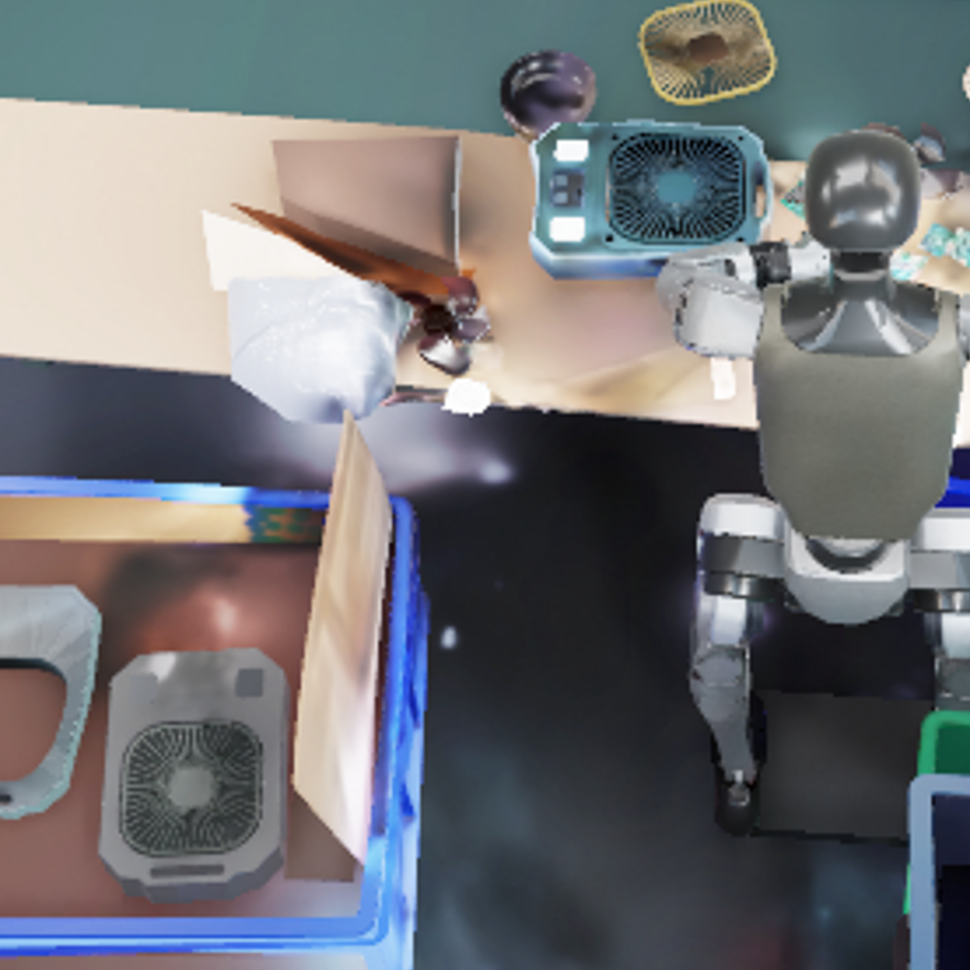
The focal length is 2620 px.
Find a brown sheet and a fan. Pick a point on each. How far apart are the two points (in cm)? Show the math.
Brown sheet: at (351, 579), depth ≈ 287.9 cm
Fan: at (225, 814), depth ≈ 288.4 cm
Offset across the image ≈ 29.4 cm
Depth offset = 288.4 - 287.9 = 0.5 cm
Total distance = sqrt(offset across the image^2 + depth offset^2) = sqrt(29.4^2 + 0.5^2) = 29.4 cm
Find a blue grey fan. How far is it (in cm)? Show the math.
Location: (695, 183)
Edge pixels: (535, 201), (773, 201)
Size in the image = 773 - 535 = 238 px
True size ≈ 27.5 cm
Depth = focal length * true size / size in the image = 2620 * 27.5 / 238 = 302.7 cm
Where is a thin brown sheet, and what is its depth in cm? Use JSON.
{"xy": [351, 264], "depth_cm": 309.4}
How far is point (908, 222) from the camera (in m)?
2.431
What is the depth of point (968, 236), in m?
3.043
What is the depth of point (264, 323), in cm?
297.4
